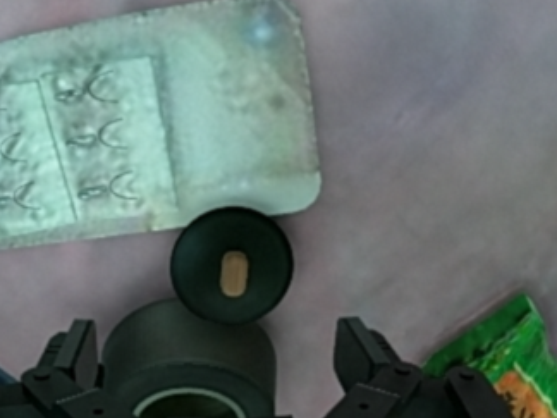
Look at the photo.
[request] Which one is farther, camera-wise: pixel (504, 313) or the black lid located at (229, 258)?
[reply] It would be pixel (504, 313).
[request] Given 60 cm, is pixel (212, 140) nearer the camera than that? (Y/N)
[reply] Y
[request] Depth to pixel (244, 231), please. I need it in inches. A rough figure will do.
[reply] I'd estimate 10 in.
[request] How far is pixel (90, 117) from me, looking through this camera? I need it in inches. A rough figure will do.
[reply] 9 in.
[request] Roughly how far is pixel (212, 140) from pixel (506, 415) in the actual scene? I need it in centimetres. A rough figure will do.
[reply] It's about 17 cm.
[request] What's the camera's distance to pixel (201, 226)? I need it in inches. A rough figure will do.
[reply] It's about 10 in away.
